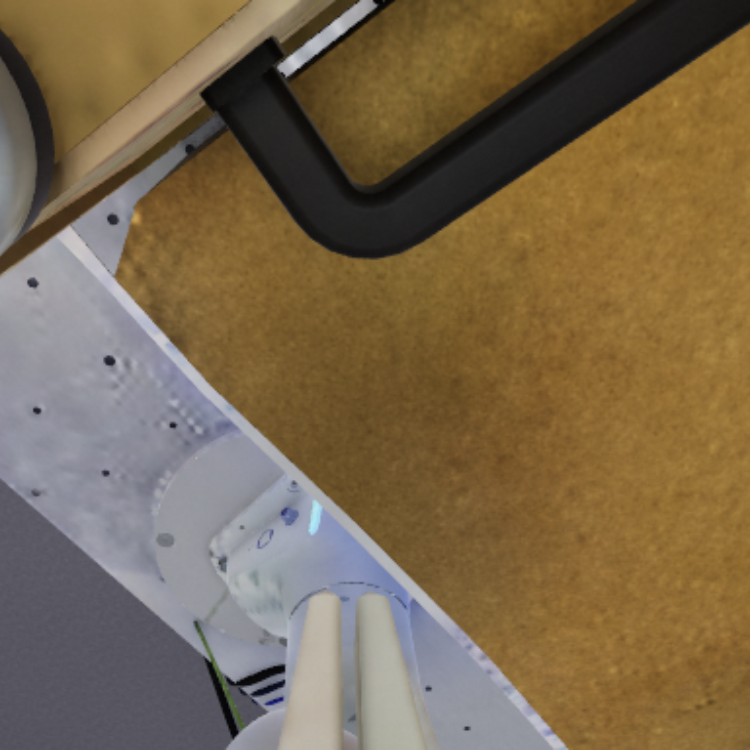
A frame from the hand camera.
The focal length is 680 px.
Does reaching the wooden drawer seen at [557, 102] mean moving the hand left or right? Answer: right
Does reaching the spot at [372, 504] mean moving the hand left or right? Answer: right
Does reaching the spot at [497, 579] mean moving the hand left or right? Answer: right
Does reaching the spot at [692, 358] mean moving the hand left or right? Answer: right
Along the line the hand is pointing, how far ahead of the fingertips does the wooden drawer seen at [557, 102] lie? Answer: 16.5 centimeters along the approach axis.
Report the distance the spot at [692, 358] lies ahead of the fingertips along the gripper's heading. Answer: About 27.9 centimeters.
